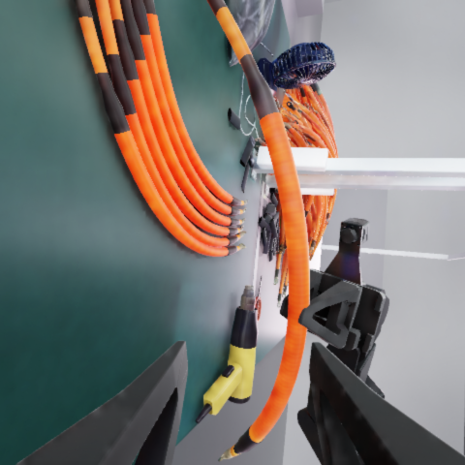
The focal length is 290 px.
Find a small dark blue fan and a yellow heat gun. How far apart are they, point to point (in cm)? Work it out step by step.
Small dark blue fan: pixel (311, 61), depth ≈ 68.0 cm
Yellow heat gun: pixel (243, 369), depth ≈ 67.8 cm
Gap in the image plane ≈ 74.1 cm
Depth gap = 68.0 − 67.8 = 0.2 cm
Total distance = √(gap in the image plane² + depth gap²) = √(74.1² + 0.2²) = 74.1 cm
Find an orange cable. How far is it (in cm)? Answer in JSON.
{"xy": [295, 300], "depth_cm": 25.5}
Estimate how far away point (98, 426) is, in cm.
5.6
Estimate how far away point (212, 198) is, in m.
0.532
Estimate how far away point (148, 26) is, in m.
0.343
